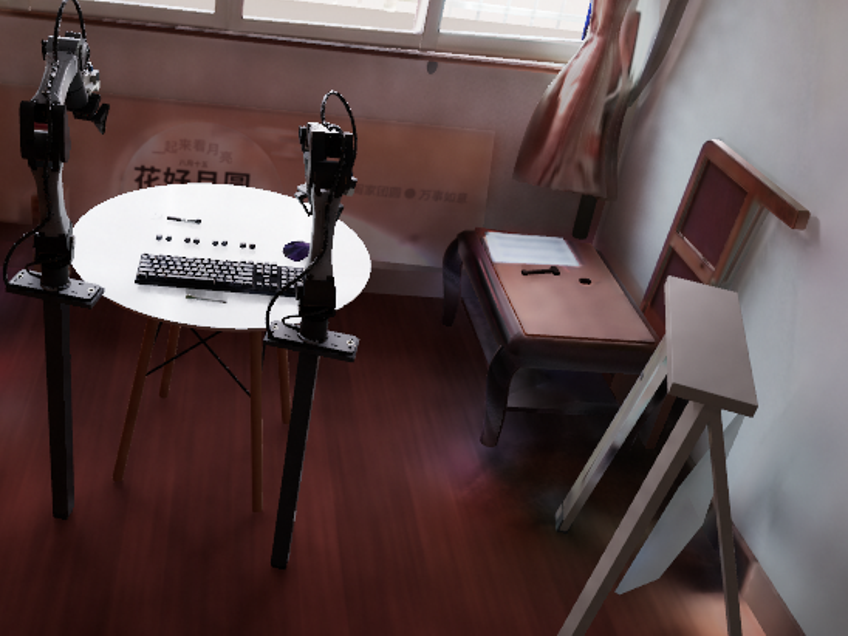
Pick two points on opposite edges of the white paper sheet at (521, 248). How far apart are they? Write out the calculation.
Actual size ≈ 31.4 cm
Edge pixels: (489, 247), (570, 250)
Size in pixels = sqrt((570 - 489)^2 + (250 - 247)^2) = 81 px
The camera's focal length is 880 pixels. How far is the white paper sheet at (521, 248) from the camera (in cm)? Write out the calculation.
Distance from the camera = focal length * actual size / size in pixels = 880 * 31.4 / 81 = 341.1 cm
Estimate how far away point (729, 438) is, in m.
2.228
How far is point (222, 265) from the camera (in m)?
2.235
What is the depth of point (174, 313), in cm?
207.1
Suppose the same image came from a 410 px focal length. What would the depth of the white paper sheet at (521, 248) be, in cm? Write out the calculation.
Distance from the camera = focal length * actual size / size in pixels = 410 * 31.4 / 81 = 158.9 cm
